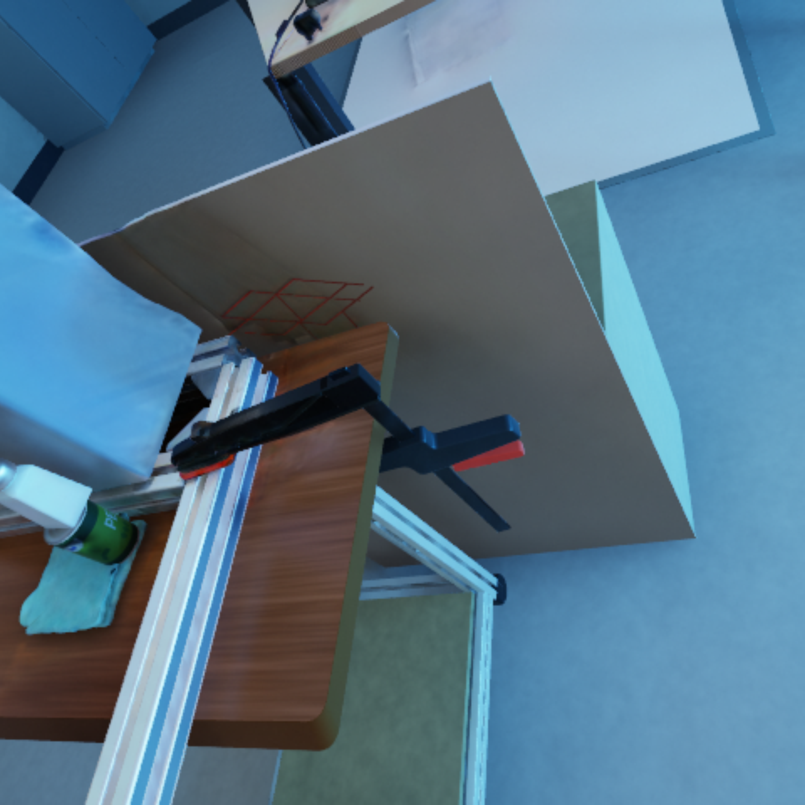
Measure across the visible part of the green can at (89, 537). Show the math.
Actual size ≈ 4.3 cm
Edges: (83, 556), (102, 506)
Size in pixels = √((102 - 83)² + (556 - 506)²) = 53 px
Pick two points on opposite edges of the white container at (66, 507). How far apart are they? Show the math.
Actual size ≈ 4.3 cm
Edges: (31, 519), (50, 472)
Size in pixels = √((50 - 31)² + (519 - 472)²) = 51 px
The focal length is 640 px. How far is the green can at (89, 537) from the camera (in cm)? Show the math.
Depth = focal length × actual size / size in pixels = 640 × 4.3 / 53 = 51.9 cm
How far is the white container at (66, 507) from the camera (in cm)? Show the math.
Depth = focal length × actual size / size in pixels = 640 × 4.3 / 51 = 54.0 cm
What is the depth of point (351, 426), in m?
0.547
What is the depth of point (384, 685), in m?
1.069
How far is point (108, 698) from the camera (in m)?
0.506
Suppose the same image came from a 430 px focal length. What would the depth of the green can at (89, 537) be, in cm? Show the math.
Depth = focal length × actual size / size in pixels = 430 × 4.3 / 53 = 34.9 cm
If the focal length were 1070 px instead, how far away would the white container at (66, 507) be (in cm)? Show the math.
Depth = focal length × actual size / size in pixels = 1070 × 4.3 / 51 = 90.2 cm
